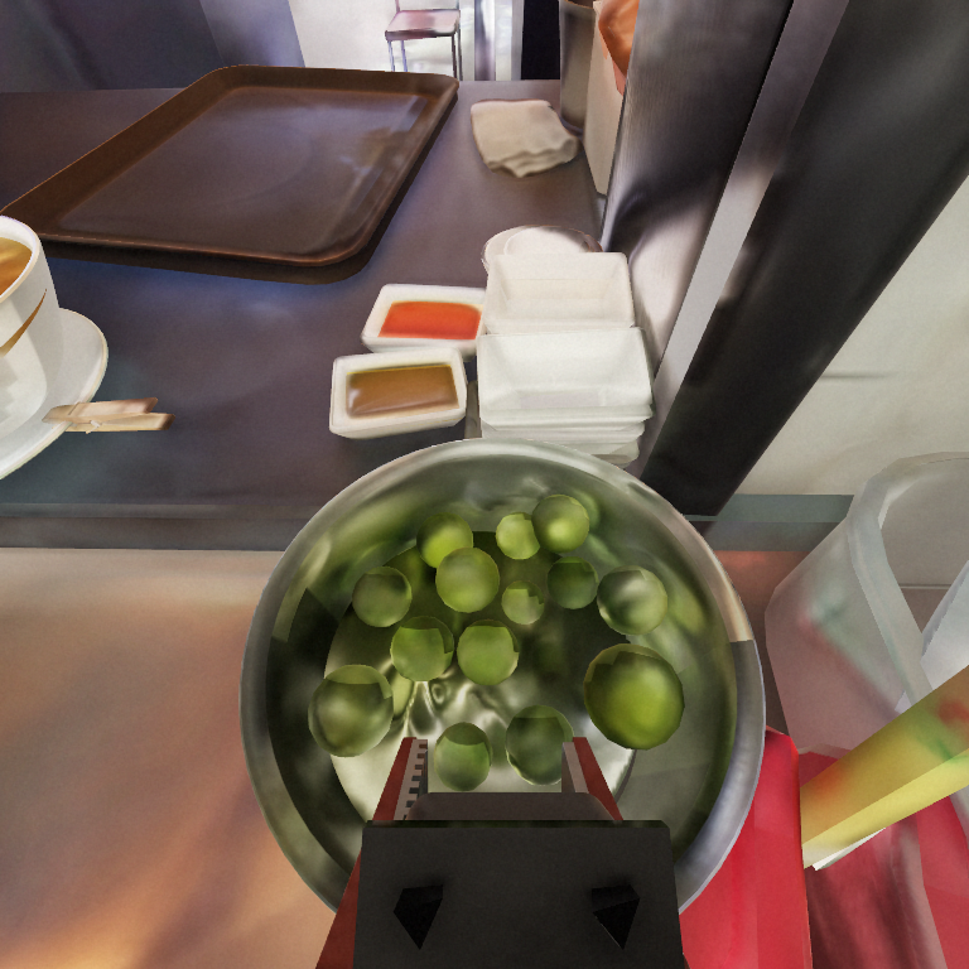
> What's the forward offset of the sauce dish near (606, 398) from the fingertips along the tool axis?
Close to 11.9 cm.
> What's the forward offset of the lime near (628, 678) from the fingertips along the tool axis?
Close to 2.3 cm.
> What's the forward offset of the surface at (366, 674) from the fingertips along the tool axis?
Close to 3.6 cm.
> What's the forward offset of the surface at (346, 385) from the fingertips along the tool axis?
Close to 17.6 cm.
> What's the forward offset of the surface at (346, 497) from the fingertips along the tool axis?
Close to 5.7 cm.
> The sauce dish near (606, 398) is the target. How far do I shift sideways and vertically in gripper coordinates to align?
Move 5.9 cm to the right and 11.3 cm up.
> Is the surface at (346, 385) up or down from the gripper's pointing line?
To aim directly at the surface at (346, 385), the end effector must shift, in its own frame, up.
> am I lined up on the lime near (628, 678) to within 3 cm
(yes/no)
No
